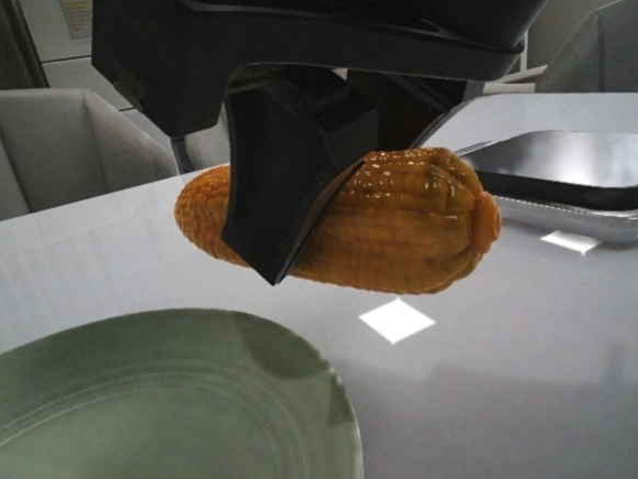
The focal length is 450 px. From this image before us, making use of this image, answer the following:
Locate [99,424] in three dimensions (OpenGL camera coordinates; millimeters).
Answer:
(-90, -76, -182)

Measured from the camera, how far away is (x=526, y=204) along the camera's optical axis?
0.295 meters

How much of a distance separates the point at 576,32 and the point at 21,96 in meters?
1.060

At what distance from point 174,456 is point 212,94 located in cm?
14.3

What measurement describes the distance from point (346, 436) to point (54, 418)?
5.28 inches

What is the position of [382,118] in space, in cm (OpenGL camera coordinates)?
(2.2, 4.1, -15.2)

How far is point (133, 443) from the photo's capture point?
0.170 m

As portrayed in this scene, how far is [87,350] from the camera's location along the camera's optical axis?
20.9cm

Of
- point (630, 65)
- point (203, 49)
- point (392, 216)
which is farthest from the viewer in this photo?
point (630, 65)

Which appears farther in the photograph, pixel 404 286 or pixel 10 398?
pixel 10 398

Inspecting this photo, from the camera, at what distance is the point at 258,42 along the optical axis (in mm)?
63

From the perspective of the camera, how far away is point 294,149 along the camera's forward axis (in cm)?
10.9

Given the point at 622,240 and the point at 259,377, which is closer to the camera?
the point at 259,377

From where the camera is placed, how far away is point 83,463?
0.164 m

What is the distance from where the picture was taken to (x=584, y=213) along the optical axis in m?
0.266

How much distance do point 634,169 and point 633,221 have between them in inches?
1.96

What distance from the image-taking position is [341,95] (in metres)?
0.091

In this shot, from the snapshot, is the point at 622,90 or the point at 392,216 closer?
the point at 392,216

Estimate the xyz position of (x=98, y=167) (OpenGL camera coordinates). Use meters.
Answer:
(-0.414, 0.135, -0.842)

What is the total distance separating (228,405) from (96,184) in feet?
2.555

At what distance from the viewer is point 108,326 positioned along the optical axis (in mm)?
212

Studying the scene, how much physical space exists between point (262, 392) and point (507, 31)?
0.489ft

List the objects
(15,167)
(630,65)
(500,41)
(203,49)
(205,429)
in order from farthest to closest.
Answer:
(630,65) → (15,167) → (205,429) → (500,41) → (203,49)
